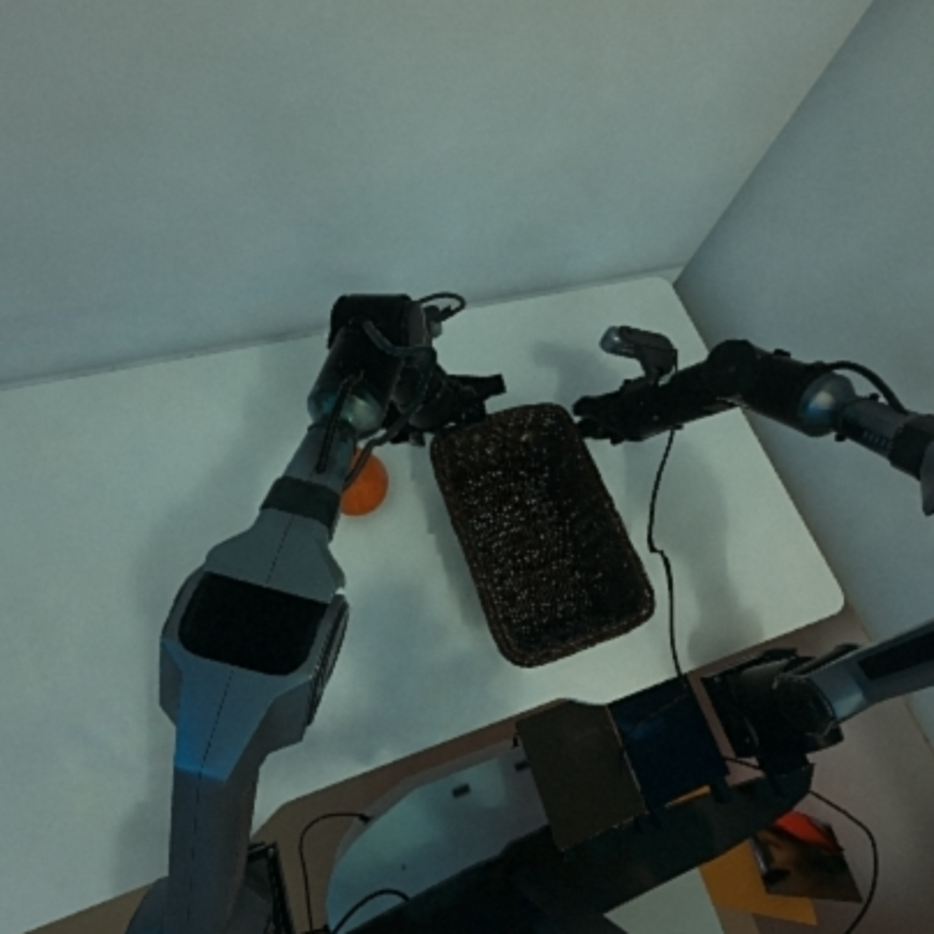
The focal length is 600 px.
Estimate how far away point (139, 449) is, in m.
0.768
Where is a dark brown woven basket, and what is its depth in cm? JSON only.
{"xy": [634, 588], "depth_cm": 70.6}
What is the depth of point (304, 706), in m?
0.349
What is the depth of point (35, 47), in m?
0.466
